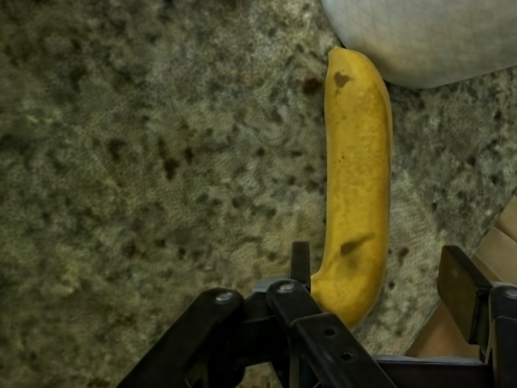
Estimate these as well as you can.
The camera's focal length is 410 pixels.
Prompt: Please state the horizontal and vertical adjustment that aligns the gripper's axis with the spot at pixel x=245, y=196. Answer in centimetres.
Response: left 6.1 centimetres / up 1.1 centimetres

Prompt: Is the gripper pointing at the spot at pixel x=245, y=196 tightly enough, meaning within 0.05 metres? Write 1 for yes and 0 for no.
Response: 0

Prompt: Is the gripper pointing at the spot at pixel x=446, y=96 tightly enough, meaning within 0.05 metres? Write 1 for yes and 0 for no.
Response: 0

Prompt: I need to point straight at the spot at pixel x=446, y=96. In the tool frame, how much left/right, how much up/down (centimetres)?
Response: right 6.2 centimetres / up 6.1 centimetres

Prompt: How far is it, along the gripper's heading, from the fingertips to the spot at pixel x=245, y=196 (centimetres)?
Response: about 5.4 centimetres

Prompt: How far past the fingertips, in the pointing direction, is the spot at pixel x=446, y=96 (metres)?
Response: about 0.114 metres

